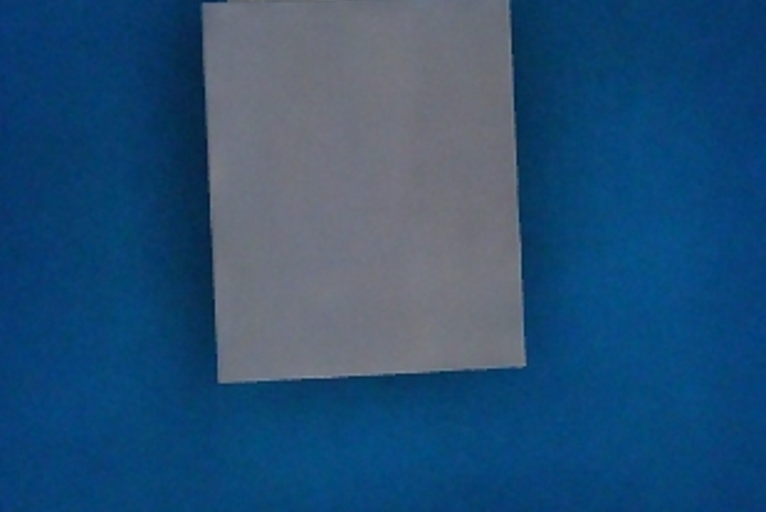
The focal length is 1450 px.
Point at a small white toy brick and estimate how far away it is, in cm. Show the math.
Location: (342, 75)
Endpoints: (208, 172), (516, 158)
Size in pixels = sqrt((516 - 208)^2 + (172 - 158)^2) = 308 px
True size ≈ 3.1 cm
Depth = focal length * true size / size in pixels = 1450 * 3.1 / 308 = 14.6 cm
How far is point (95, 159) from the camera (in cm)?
16.1
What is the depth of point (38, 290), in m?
0.161
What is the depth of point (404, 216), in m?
0.148
